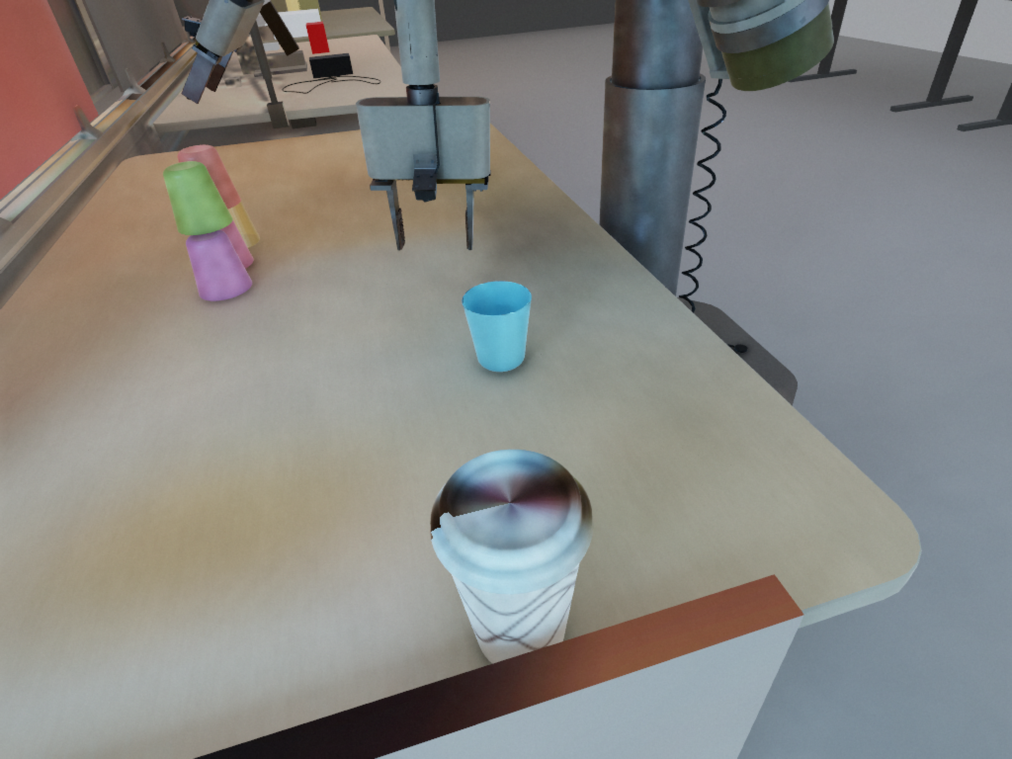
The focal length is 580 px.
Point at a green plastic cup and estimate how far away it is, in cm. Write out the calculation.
Position in the image: (188, 178)
Opposite edges: (188, 161), (207, 233)
Size in the image = √((207 - 188)² + (233 - 161)²) = 74 px
True size ≈ 9.9 cm
Depth = focal length · true size / size in the image = 580 · 9.9 / 74 = 77.6 cm
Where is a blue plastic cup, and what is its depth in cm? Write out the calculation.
Position in the image: (495, 346)
Opposite edges: (488, 369), (498, 280)
Size in the image = √((498 - 488)² + (369 - 280)²) = 90 px
True size ≈ 10.1 cm
Depth = focal length · true size / size in the image = 580 · 10.1 / 90 = 65.1 cm
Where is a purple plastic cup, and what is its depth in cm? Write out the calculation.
Position in the image: (233, 279)
Opposite edges: (210, 232), (228, 298)
Size in the image = √((228 - 210)² + (298 - 232)²) = 68 px
True size ≈ 9.4 cm
Depth = focal length · true size / size in the image = 580 · 9.4 / 68 = 80.2 cm
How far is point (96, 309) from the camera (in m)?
0.835
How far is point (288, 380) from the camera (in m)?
0.670
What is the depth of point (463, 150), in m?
0.679
